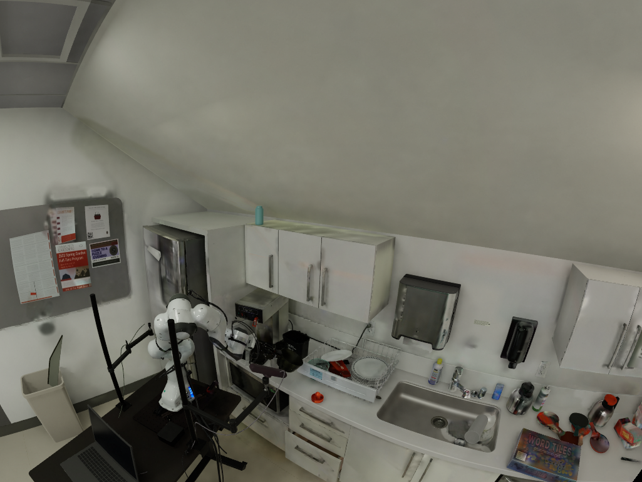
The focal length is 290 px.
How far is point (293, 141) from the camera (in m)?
1.166
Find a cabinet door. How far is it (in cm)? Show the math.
Position in the image: (255, 248)
Opposite edges: (261, 288), (262, 226)
Size in pixels = √((262 - 261)² + (288 - 226)²) = 62 px
Physical size ≈ 45.5 cm
Depth = focal length × physical size / size in pixels = 290 × 45.5 / 62 = 212.8 cm
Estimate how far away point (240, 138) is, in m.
1.287
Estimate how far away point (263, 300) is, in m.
1.900
